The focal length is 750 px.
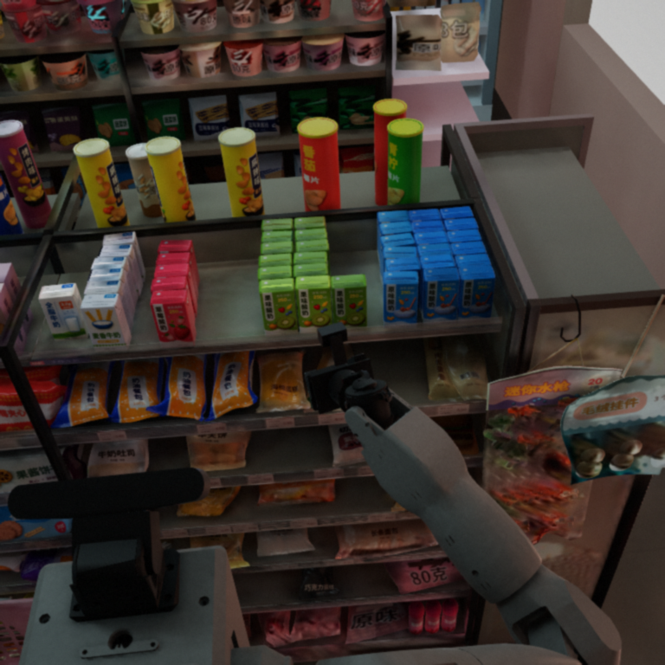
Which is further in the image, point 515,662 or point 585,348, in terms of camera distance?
point 585,348

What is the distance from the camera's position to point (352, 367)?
1.209 meters

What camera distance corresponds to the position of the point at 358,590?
2.000m

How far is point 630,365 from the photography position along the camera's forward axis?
143.0cm

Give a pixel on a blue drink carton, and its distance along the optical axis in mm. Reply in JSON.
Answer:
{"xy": [399, 303], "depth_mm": 1392}

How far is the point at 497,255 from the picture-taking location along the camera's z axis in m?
1.428

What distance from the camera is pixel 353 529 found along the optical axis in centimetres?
184.2

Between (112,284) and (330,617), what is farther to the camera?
(330,617)

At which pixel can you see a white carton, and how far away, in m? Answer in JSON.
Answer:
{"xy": [122, 250], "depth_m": 1.491}

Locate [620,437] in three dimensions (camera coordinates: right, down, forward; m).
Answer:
(0.559, 0.204, 1.451)

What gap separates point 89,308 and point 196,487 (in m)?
0.772

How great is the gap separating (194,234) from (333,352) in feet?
1.803

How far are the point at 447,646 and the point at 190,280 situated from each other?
135.1 cm

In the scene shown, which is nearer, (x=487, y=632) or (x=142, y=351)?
(x=142, y=351)

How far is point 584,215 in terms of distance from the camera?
1653 mm

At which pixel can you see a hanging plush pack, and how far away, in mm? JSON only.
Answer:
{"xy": [623, 437], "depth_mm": 1452}

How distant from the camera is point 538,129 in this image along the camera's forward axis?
185.6cm

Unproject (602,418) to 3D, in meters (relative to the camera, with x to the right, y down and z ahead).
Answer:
(0.516, 0.165, 1.432)

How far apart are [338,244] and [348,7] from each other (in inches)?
55.25

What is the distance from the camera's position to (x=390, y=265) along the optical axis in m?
1.408

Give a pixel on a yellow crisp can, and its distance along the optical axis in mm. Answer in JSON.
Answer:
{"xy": [249, 192], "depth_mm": 1559}
